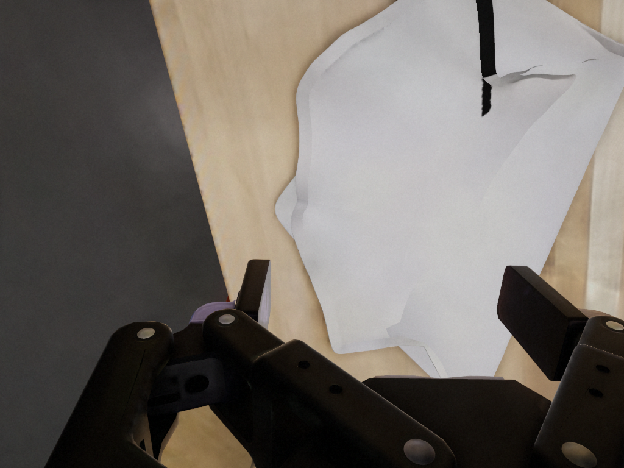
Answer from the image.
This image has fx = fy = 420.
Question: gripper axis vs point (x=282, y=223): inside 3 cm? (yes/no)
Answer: No.

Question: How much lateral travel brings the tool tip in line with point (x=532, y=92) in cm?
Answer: right by 13.3

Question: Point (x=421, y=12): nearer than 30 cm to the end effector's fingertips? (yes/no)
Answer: Yes.

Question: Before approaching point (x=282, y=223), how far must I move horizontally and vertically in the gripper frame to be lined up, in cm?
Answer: left by 4.8, down by 4.6

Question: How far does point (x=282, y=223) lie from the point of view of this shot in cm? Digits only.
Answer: 35.1

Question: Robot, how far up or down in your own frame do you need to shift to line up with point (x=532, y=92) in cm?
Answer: up by 5.8

